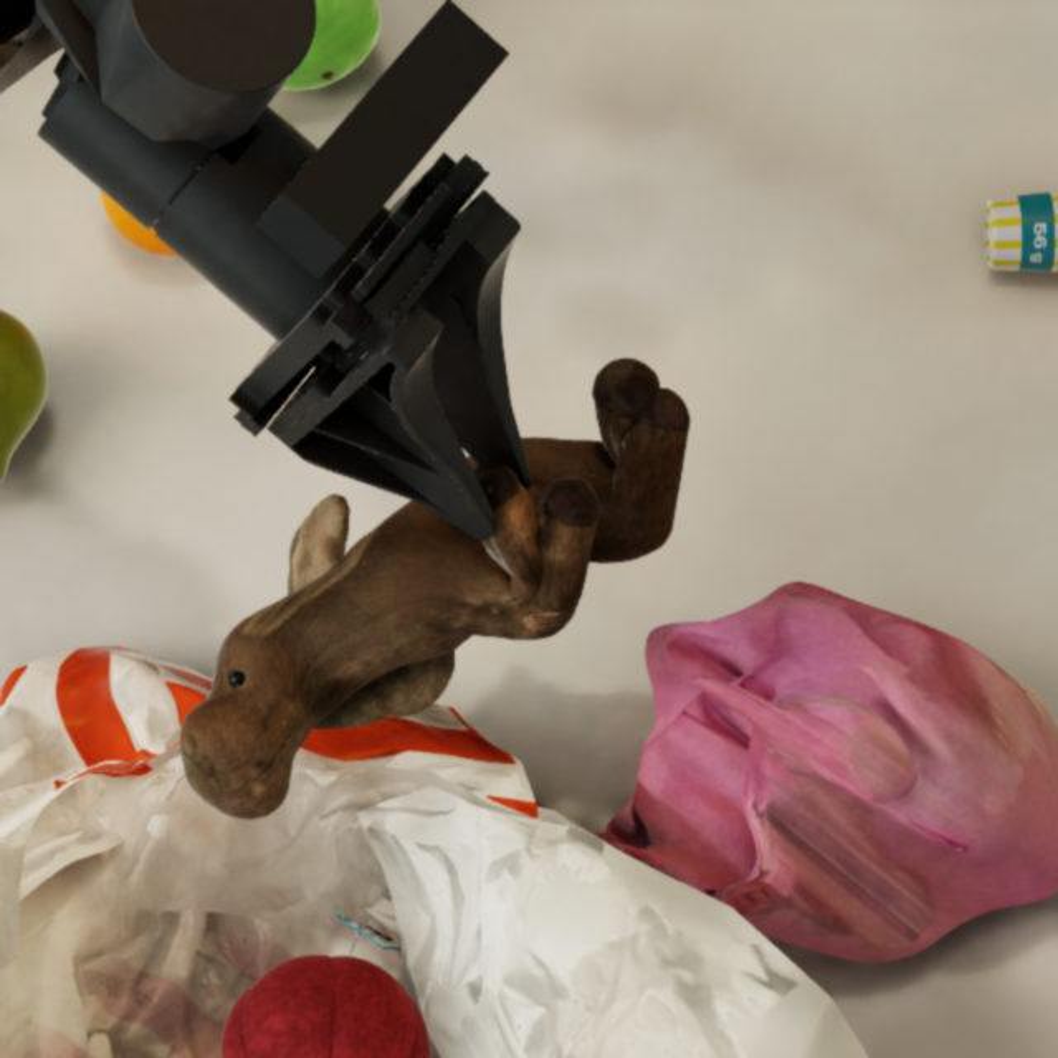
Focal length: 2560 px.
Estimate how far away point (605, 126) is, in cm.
128.4
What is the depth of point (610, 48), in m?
1.314
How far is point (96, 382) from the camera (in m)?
1.185
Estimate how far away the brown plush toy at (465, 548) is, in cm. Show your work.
Physical span ≈ 21.6 cm
Endpoints: (180, 729), (687, 409)
Apparent span = √((687 − 180)² + (729 − 409)²) = 600 px
Depth = focal length × physical span / apparent span = 2560 × 21.6 / 600 = 92.2 cm
